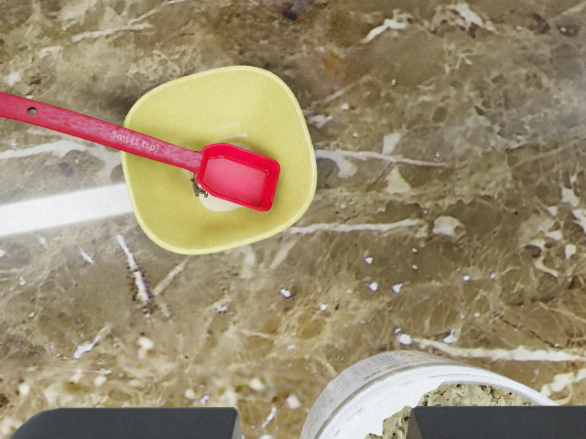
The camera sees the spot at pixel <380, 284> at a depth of 0.29 meters.
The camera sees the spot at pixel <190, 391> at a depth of 0.28 meters.
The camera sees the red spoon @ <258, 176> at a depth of 0.30 meters.
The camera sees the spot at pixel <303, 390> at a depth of 0.28 meters.
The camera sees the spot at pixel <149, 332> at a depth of 0.29 meters.
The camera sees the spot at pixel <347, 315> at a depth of 0.29 meters.
